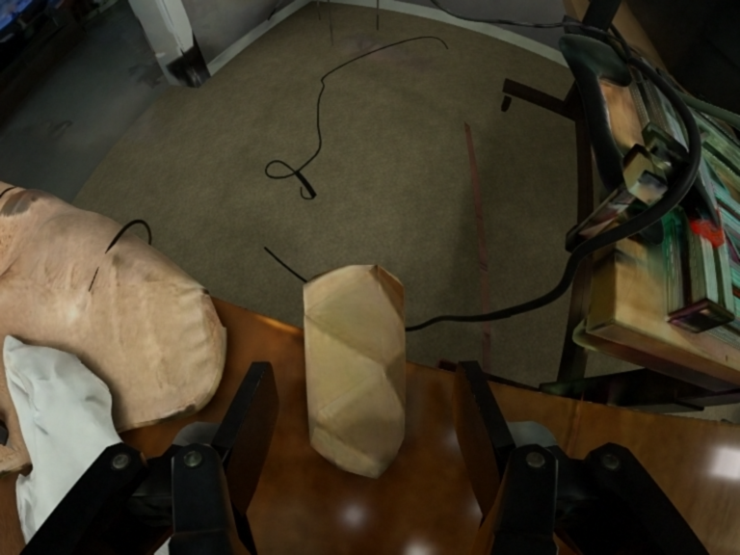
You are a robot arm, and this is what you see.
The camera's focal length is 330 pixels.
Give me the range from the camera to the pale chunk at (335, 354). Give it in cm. About 10.3 centimetres
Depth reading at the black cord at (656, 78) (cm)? About 12.7 centimetres
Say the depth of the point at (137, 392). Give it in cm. About 11.8 centimetres
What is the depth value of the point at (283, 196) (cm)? About 108.1 centimetres
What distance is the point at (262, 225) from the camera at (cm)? About 104.0 centimetres
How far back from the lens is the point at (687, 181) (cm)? About 10.8 centimetres
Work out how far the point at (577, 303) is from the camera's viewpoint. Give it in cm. About 68.9 centimetres
